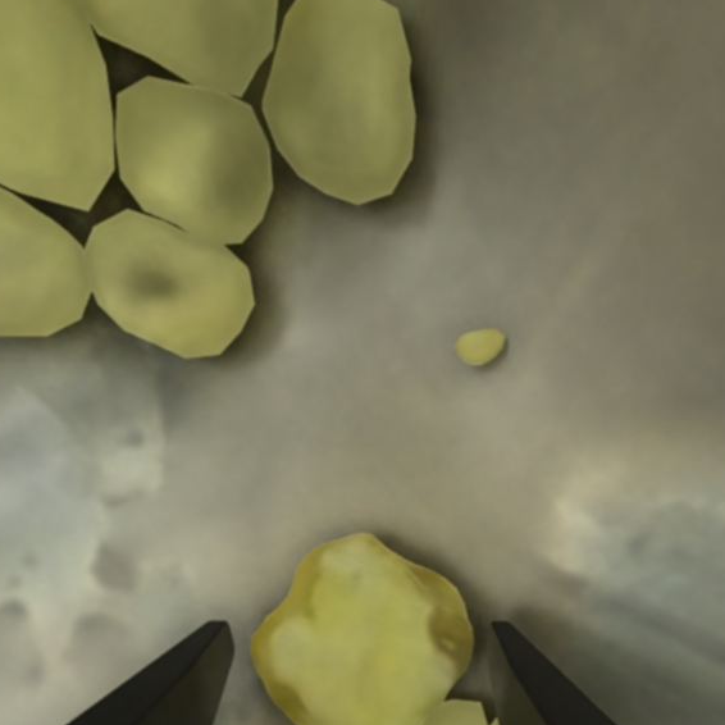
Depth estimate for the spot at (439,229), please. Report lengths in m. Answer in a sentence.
The distance from the camera to the spot at (439,229) is 0.105 m.

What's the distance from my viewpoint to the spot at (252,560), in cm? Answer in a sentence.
The distance from the camera to the spot at (252,560) is 9.8 cm.

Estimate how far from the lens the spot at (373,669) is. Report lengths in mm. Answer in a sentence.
The distance from the camera to the spot at (373,669) is 70 mm.

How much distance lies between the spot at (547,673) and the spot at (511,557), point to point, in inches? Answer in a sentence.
distance from the spot at (547,673) to the spot at (511,557) is roughly 1.4 in

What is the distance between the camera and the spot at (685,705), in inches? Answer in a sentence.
The spot at (685,705) is at a depth of 3.0 in.

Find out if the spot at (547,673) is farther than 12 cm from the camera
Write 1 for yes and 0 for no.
0

